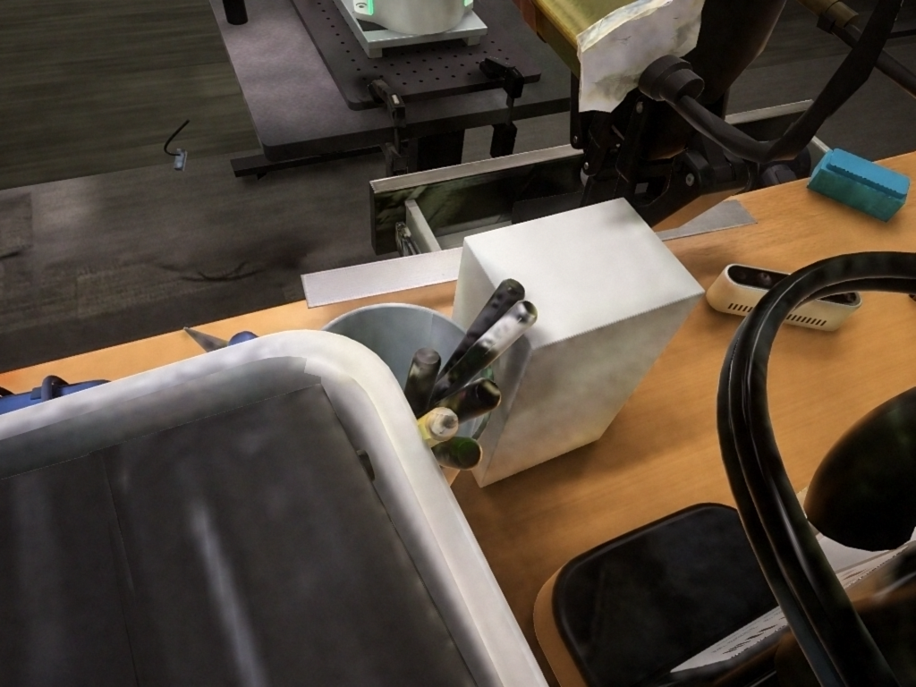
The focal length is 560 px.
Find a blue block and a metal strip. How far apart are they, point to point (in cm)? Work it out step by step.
Blue block: at (874, 190), depth ≈ 42.4 cm
Metal strip: at (342, 284), depth ≈ 31.7 cm
Difference in the image plane ≈ 39.3 cm
Depth difference = 42.4 - 31.7 = 10.7 cm
Total distance = sqrt(difference in the image plane^2 + depth difference^2) = sqrt(39.3^2 + 10.7^2) = 40.7 cm
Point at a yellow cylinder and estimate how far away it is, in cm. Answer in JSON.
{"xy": [438, 428], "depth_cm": 11.2}
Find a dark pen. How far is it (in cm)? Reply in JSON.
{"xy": [487, 352], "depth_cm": 18.0}
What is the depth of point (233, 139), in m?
1.910
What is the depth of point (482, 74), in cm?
82.2
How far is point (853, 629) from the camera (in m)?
0.081
